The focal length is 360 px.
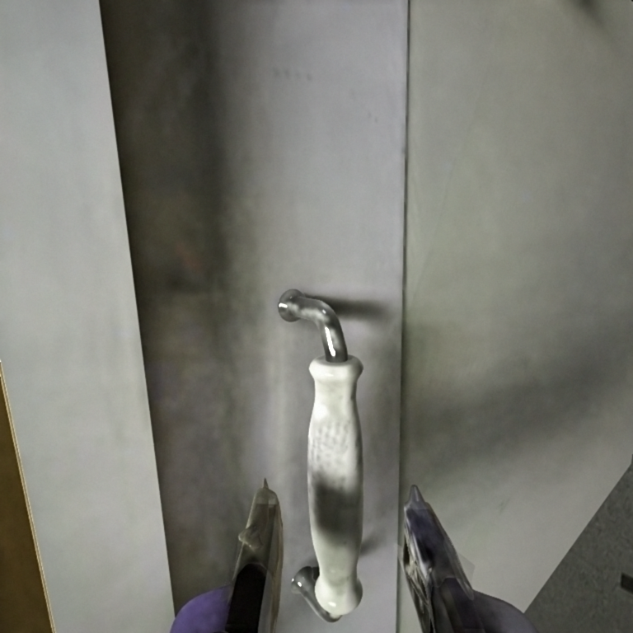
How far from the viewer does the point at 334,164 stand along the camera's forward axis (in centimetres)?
14.9

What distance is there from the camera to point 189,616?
0.079m

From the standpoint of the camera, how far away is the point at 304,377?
0.154 meters

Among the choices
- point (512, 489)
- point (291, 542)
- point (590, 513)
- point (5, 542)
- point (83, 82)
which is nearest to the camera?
point (83, 82)

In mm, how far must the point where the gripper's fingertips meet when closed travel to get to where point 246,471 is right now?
48

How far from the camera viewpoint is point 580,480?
0.450 m

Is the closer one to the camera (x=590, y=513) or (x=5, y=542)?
(x=5, y=542)

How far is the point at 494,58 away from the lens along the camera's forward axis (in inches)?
8.33

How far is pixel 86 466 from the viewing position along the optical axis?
0.089 m

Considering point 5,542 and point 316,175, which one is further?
point 5,542

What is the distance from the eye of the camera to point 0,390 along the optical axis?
0.727ft

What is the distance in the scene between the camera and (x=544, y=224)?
284 millimetres

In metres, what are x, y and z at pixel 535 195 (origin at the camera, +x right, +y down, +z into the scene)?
(0.162, -0.089, 0.267)

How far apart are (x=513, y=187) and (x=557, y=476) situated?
325mm

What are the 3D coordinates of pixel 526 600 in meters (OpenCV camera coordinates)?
(0.223, 0.302, 0.383)

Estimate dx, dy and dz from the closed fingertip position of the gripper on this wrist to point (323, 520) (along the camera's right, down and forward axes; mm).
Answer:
(-6, 5, 17)

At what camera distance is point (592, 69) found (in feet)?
0.982

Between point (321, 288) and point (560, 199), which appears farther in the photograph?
point (560, 199)

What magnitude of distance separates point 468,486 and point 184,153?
0.279m

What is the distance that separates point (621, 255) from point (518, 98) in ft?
1.011

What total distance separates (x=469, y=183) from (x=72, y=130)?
200 millimetres

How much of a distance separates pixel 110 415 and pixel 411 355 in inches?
6.00

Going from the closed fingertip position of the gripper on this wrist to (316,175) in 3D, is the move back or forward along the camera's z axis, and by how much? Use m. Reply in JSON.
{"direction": "forward", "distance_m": 0.032}

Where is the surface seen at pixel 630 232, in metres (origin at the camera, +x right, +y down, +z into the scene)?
(0.377, -0.101, 0.434)

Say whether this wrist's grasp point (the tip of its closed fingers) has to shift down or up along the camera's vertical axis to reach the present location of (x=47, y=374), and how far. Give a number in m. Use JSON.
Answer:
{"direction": "up", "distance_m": 0.054}

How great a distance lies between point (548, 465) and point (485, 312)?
23.2cm

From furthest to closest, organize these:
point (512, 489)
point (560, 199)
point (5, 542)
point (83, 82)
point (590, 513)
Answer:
point (590, 513), point (512, 489), point (560, 199), point (5, 542), point (83, 82)
